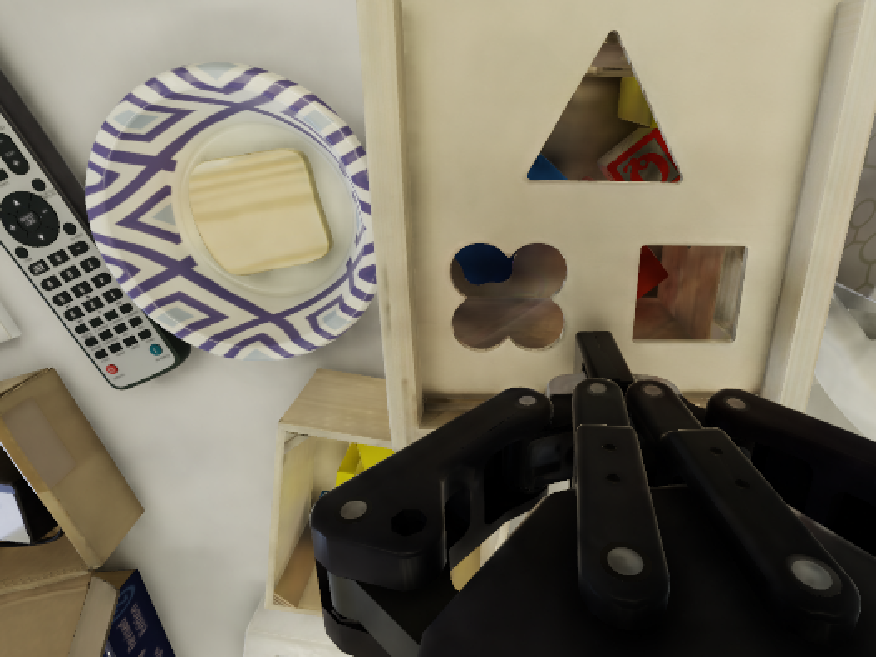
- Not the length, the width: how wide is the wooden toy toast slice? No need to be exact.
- I'd put it at 7 centimeters.
